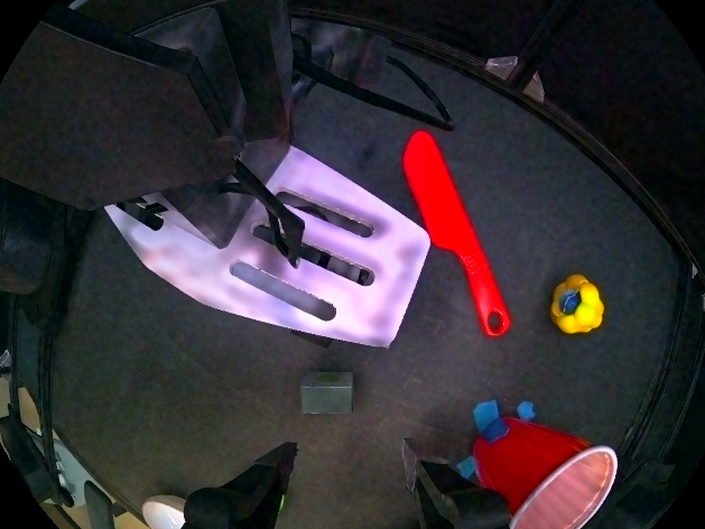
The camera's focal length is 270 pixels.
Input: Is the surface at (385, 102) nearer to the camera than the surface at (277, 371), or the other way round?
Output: The surface at (385, 102)
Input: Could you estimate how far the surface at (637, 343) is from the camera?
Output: Around 0.206 m
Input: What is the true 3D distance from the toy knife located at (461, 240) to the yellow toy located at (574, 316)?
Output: Around 0.123 m
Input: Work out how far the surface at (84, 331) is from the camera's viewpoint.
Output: Around 0.219 m
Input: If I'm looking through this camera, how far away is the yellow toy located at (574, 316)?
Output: Around 0.176 m
